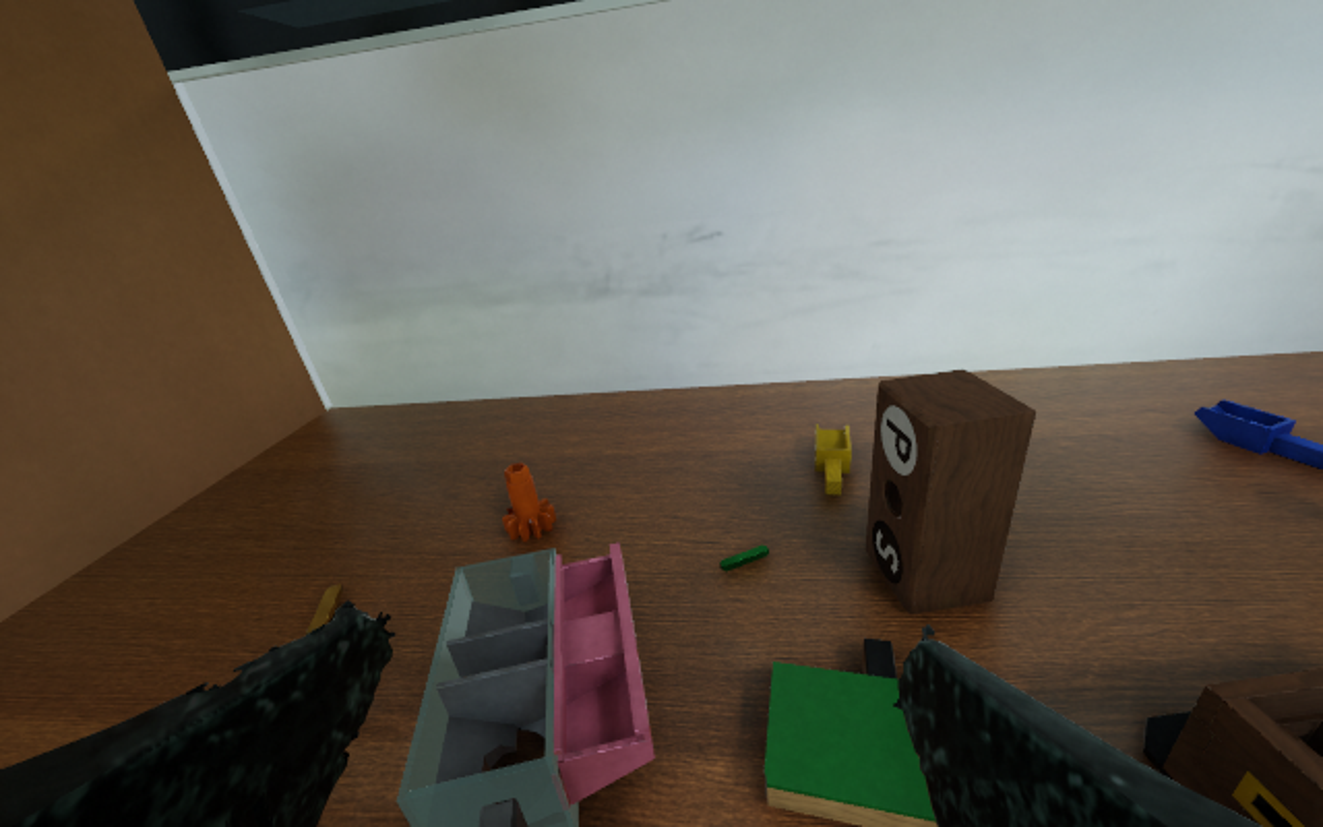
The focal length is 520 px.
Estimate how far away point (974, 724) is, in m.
0.072
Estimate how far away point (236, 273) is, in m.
0.590
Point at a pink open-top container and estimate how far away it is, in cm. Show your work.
Location: (550, 668)
Opposite edges: (421, 700), (642, 680)
Size in the image = sqrt((642 - 421)^2 + (700 - 680)^2) = 222 px
Physical size ≈ 9.6 cm
Depth = focal length * physical size / size in the image = 520 * 9.6 / 222 = 22.5 cm
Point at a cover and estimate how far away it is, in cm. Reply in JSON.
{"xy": [941, 426], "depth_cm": 25.0}
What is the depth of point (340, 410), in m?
0.693
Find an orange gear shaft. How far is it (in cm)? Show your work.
Location: (534, 513)
Opposite edges: (528, 539), (531, 473)
Size in the image = sqrt((531 - 528)^2 + (539 - 473)^2) = 66 px
Physical size ≈ 5.2 cm
Depth = focal length * physical size / size in the image = 520 * 5.2 / 66 = 41.0 cm
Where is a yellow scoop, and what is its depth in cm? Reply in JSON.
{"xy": [827, 460], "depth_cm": 43.3}
